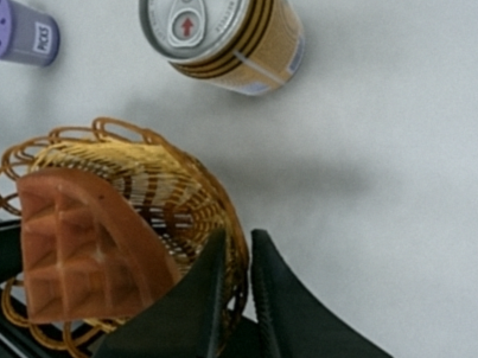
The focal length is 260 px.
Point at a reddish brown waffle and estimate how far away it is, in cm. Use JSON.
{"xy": [76, 259], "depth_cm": 12.2}
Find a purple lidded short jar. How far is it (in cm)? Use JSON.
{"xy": [29, 37], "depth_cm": 27.4}
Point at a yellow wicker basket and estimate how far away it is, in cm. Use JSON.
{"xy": [113, 148], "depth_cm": 13.6}
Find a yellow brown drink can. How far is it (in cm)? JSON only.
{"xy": [234, 2], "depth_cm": 9.9}
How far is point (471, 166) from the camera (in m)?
0.140
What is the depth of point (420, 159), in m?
0.150
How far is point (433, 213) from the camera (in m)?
0.149
